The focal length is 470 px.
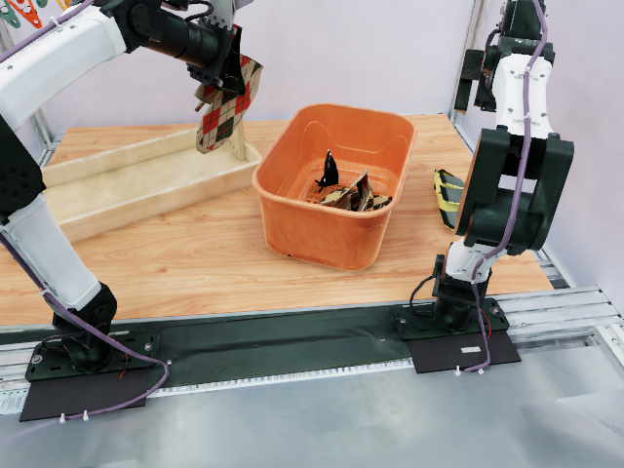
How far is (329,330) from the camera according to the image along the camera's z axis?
0.82m

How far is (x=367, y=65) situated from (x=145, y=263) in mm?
825

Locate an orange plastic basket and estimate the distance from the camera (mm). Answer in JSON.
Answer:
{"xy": [324, 245], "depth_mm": 885}

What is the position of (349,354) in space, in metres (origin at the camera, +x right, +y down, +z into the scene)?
(0.063, 0.202, 0.787)

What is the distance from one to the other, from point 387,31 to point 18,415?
1192 millimetres

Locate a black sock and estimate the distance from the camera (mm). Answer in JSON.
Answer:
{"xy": [332, 175], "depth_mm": 1095}

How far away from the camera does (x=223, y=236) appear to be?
1.01 m

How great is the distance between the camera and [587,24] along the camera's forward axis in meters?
0.88

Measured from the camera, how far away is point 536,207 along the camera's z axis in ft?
1.60

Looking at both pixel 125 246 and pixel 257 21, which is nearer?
pixel 125 246

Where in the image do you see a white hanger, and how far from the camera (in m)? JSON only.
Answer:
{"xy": [26, 16], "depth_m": 0.783}

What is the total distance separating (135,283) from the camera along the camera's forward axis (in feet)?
2.97

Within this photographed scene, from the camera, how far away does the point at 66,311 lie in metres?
0.65

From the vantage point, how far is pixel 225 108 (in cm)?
81.6

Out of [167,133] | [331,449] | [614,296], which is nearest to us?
[331,449]

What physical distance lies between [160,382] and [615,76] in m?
0.93

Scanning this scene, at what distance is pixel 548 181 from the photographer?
0.48 meters

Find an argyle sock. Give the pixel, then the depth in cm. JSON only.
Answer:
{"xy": [364, 190], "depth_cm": 100.6}

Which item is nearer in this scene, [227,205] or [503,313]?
[503,313]

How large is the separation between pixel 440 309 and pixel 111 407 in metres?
0.55

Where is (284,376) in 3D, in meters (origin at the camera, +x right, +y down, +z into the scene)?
(-0.045, 0.231, 0.758)
